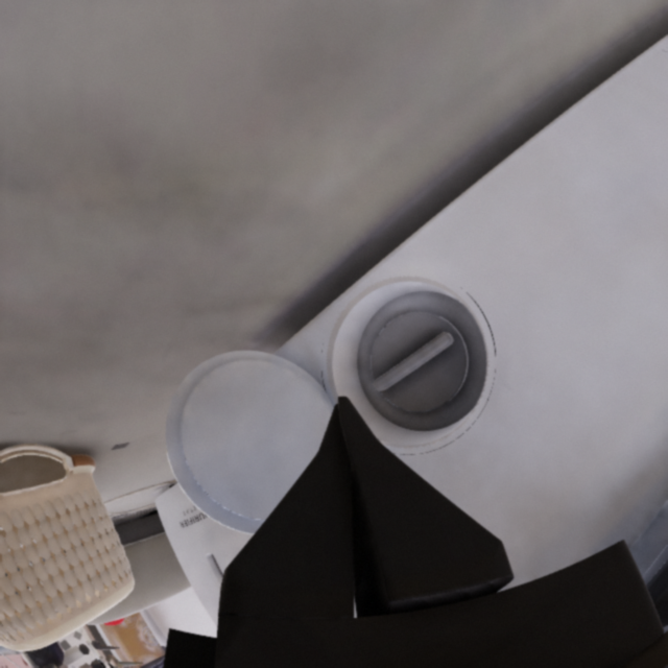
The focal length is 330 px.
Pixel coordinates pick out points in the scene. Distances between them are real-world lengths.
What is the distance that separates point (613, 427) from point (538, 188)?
0.443 feet

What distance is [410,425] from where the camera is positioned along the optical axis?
216 millimetres

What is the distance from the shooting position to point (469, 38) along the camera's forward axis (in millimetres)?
98

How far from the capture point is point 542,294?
14.5 centimetres

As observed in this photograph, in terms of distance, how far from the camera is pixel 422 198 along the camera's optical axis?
207 millimetres

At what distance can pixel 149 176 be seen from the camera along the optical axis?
99mm

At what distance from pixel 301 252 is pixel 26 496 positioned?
311 mm

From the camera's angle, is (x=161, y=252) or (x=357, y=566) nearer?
(x=357, y=566)

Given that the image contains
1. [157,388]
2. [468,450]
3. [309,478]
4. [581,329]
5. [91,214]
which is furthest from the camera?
[157,388]

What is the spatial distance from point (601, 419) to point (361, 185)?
180mm

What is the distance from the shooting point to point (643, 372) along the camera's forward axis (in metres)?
0.112

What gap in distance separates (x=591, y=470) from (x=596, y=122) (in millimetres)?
201

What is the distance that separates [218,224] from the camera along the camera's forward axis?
0.141 m

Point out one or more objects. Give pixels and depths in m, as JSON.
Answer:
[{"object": "cream laundry basket", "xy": [73, 509], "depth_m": 0.206}, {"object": "gray drain filter", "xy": [408, 364], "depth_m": 0.195}]

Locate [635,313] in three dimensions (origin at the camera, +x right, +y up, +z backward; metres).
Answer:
(0.153, 0.010, -0.116)

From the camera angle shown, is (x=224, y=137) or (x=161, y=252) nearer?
(x=224, y=137)

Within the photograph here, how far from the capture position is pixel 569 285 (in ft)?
0.450

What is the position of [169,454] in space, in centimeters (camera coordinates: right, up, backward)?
(-8.0, -5.9, -13.8)
